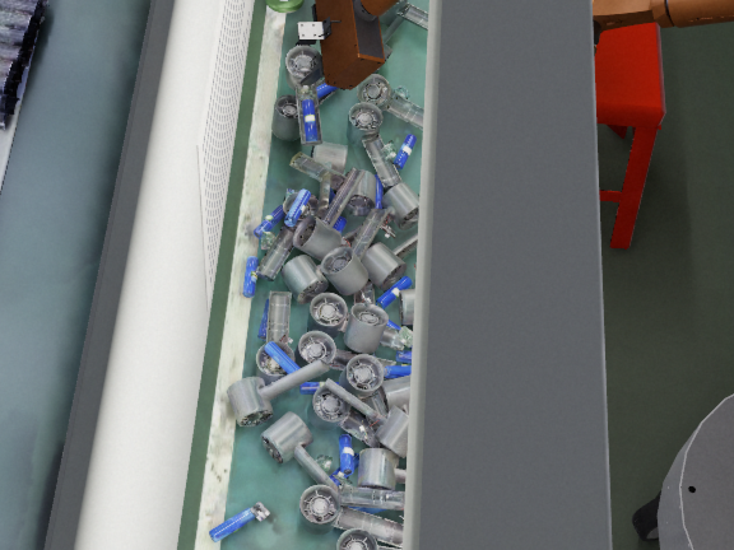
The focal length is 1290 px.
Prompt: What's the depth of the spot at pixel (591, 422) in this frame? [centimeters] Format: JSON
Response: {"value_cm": 67}

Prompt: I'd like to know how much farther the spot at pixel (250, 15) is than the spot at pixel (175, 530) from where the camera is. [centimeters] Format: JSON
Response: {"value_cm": 36}

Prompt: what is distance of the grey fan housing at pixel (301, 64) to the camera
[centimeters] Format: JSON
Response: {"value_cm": 186}

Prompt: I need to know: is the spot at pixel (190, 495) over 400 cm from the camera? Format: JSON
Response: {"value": false}

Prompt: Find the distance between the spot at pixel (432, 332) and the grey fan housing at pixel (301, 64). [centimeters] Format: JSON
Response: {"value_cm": 123}

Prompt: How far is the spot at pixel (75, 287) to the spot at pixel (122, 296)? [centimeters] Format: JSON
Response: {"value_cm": 114}

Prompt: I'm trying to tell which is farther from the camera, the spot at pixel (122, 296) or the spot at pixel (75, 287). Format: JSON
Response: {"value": "spot at pixel (75, 287)"}

